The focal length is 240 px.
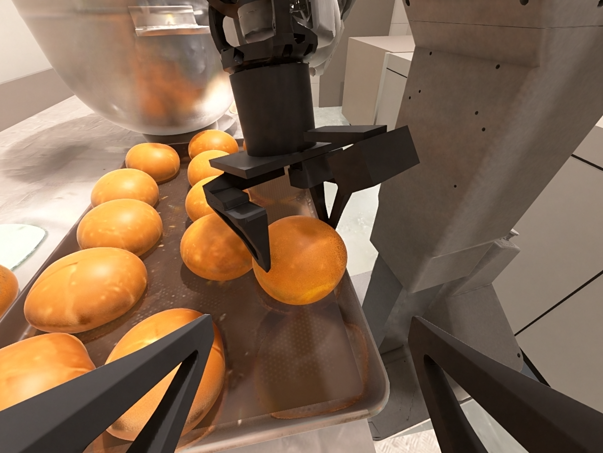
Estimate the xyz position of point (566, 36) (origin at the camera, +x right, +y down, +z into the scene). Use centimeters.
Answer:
(22.2, -15.9, 20.0)

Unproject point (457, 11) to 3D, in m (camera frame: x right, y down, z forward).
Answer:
(0.159, -0.220, 0.245)

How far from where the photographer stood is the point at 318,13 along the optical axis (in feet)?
0.61

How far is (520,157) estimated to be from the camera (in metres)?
0.29

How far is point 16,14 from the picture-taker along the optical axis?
0.81 m

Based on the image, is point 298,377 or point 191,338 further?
point 298,377

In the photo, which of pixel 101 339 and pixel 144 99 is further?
pixel 144 99

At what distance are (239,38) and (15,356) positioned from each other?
31.0cm

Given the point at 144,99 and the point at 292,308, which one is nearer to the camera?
the point at 292,308

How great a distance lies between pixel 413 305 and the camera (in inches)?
23.21

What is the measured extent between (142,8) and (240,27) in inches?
13.02

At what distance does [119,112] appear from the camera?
0.49m

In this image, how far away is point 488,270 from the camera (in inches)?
25.04

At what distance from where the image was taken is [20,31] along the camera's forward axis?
821 mm

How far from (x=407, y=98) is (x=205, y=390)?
447 millimetres

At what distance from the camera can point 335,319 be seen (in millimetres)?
270

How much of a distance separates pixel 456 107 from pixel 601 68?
120mm
